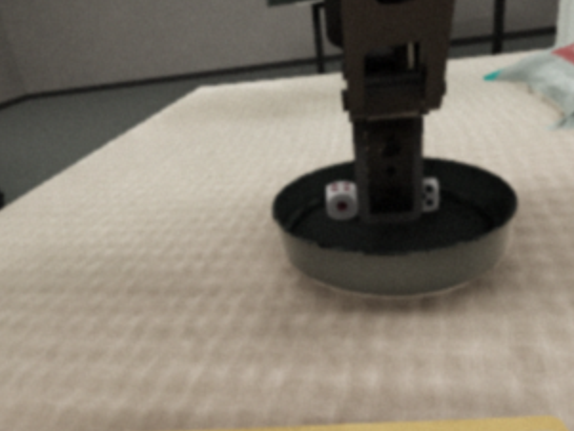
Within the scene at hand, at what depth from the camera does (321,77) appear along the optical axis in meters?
0.510

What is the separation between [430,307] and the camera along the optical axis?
14.3 cm

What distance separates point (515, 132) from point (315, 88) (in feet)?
0.739

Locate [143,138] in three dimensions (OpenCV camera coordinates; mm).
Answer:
(-118, -64, 372)

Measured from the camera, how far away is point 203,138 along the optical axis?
1.140 feet

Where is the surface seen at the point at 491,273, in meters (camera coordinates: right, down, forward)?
(0.063, 0.018, 0.155)

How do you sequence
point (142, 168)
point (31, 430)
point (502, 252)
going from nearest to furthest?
point (31, 430), point (502, 252), point (142, 168)

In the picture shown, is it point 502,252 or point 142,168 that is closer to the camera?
point 502,252

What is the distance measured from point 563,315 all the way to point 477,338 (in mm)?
25

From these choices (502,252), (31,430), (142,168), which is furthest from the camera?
(142,168)

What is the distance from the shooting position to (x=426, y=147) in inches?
10.52

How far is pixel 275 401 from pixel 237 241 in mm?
87

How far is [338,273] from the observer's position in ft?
0.471

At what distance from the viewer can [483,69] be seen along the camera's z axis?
1.417 ft

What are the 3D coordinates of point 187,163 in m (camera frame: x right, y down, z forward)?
(-0.065, -0.035, 0.297)

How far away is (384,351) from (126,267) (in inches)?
4.21

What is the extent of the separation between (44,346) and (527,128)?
0.264 metres

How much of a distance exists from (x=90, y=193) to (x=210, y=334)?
0.165 meters

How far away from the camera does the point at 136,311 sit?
156mm

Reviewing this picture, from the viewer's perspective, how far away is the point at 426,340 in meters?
0.131

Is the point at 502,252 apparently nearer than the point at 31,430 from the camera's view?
No

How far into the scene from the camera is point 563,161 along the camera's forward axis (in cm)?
22.8
